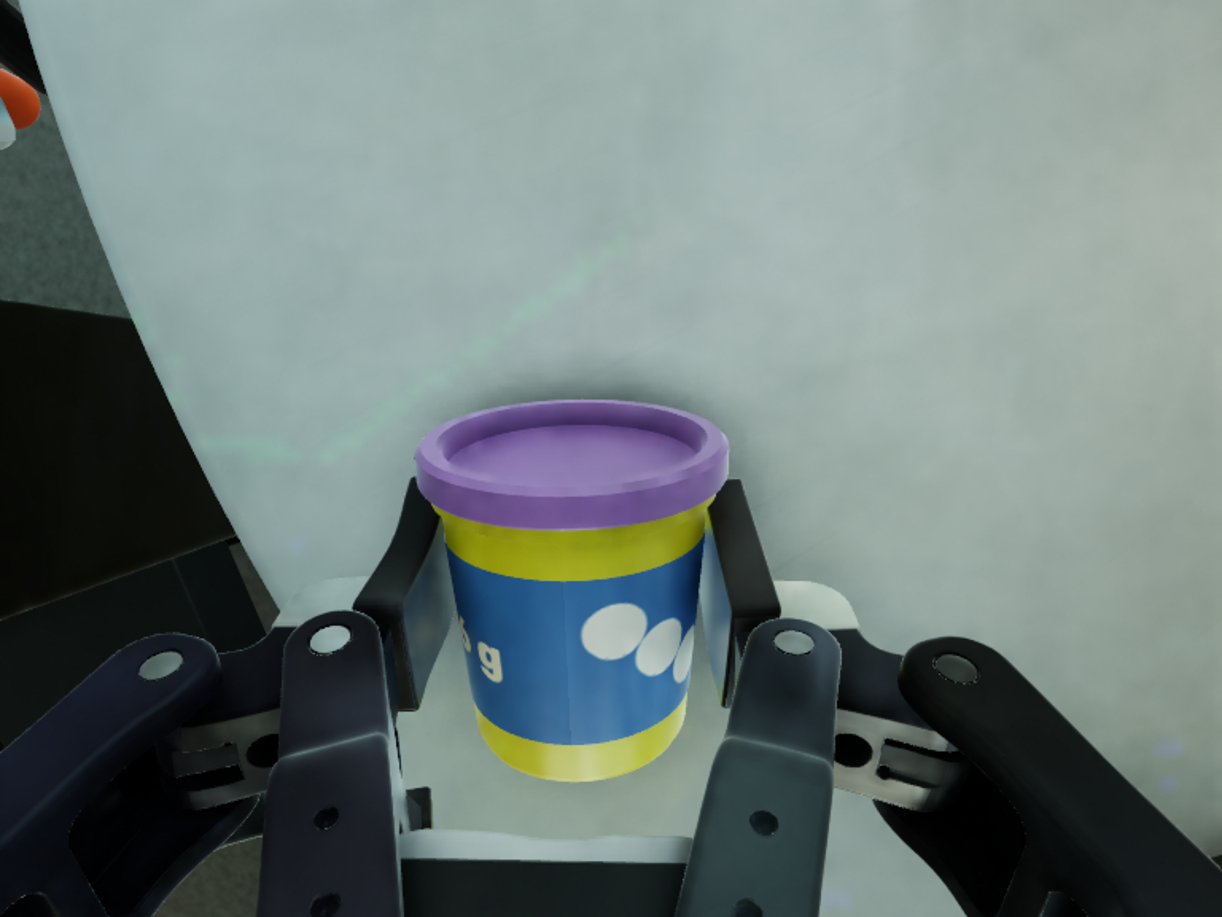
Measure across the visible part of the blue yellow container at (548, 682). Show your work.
True size: about 3.8 cm
Opposite edges: (463, 644), (693, 636)
Size in pixels = sqrt((693 - 463)^2 + (644 - 636)^2) = 230 px
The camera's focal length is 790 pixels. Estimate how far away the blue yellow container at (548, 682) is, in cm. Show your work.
Distance = focal length * true size / size in pixels = 790 * 3.8 / 230 = 13.1 cm
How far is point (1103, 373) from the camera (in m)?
0.152
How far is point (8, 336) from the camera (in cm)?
22.0
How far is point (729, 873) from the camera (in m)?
0.071
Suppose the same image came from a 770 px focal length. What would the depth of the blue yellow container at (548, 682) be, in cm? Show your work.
Distance = focal length * true size / size in pixels = 770 * 3.8 / 230 = 12.7 cm
